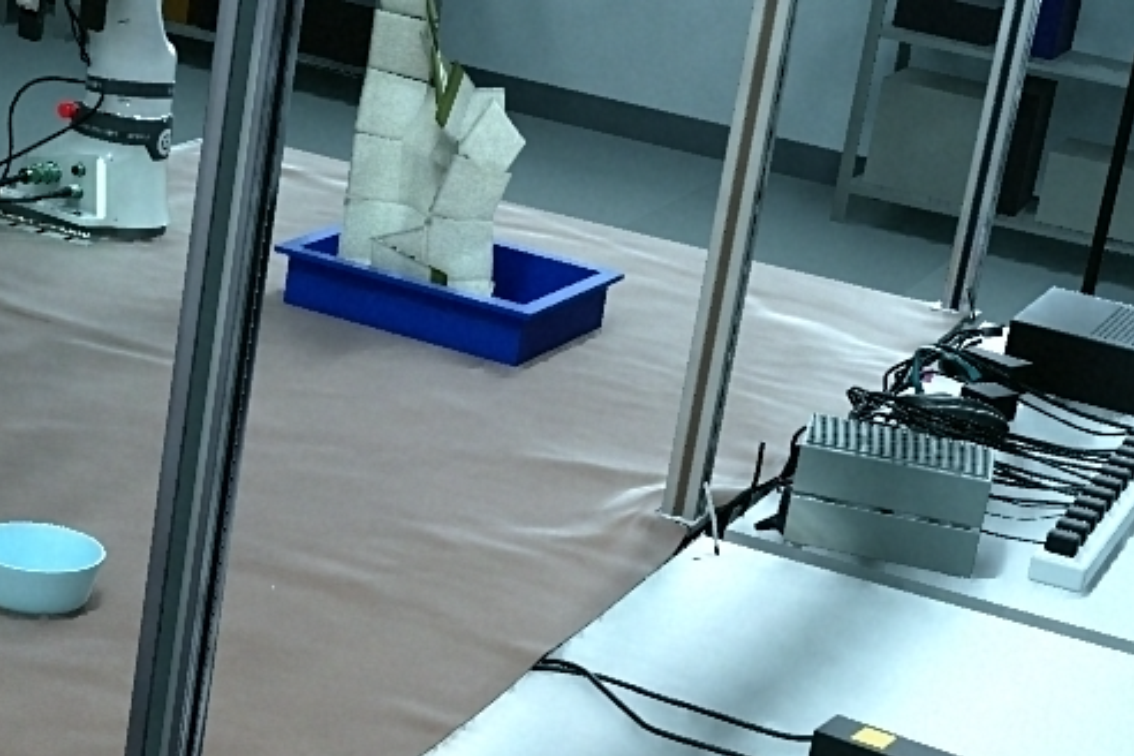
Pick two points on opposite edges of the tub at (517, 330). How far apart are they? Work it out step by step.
True size ≈ 41.6 cm
Edge pixels: (281, 244), (598, 327)
Apparent size = √((598 - 281)² + (327 - 244)²) = 328 px
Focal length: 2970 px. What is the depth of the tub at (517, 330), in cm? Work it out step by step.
Depth = focal length × true size / apparent size = 2970 × 41.6 / 328 = 376.7 cm
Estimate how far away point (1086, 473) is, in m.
3.53
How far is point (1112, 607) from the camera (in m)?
3.09
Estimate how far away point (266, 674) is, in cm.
257.0
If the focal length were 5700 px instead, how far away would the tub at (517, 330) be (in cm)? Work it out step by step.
Depth = focal length × true size / apparent size = 5700 × 41.6 / 328 = 722.9 cm
